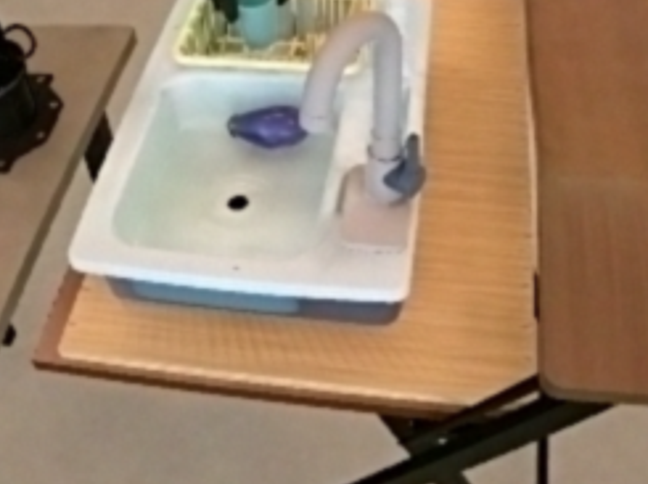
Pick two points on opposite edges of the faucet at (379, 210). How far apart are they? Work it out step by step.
Physical size ~ 5.0 cm
Edge pixels: (343, 205), (409, 214)
Size in pixels = sqrt((409 - 343)**2 + (214 - 205)**2) = 67 px
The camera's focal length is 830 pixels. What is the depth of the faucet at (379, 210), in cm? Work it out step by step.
Distance from the camera = focal length * physical size / size in pixels = 830 * 5.0 / 67 = 61.9 cm
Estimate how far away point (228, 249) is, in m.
0.687
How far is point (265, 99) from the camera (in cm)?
75.3
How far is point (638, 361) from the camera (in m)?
0.512
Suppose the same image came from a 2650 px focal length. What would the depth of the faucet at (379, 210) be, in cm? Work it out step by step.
Distance from the camera = focal length * physical size / size in pixels = 2650 * 5.0 / 67 = 197.8 cm
